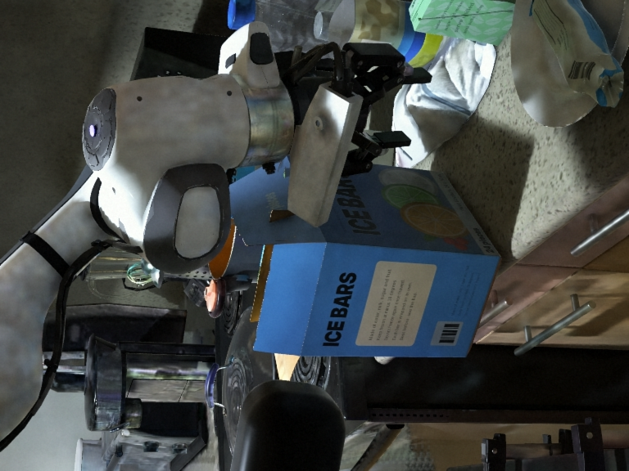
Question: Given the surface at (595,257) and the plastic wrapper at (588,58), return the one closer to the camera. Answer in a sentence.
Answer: The plastic wrapper at (588,58) is closer to the camera.

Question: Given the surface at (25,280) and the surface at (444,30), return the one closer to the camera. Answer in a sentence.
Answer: The surface at (25,280) is closer to the camera.

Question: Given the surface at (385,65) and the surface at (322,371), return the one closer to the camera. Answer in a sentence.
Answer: The surface at (385,65) is closer to the camera.

